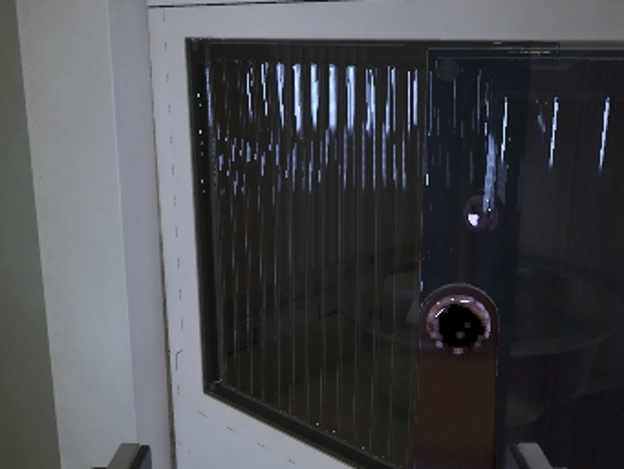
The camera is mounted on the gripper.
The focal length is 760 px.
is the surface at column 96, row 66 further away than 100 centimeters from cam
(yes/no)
No

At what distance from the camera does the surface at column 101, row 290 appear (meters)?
Approx. 0.786 meters

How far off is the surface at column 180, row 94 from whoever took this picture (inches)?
Approx. 16.2 inches

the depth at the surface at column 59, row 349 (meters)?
Approx. 0.875 meters

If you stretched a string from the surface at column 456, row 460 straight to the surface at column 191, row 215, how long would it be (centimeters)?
Approx. 27.6 centimeters

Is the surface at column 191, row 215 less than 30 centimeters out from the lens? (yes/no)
No

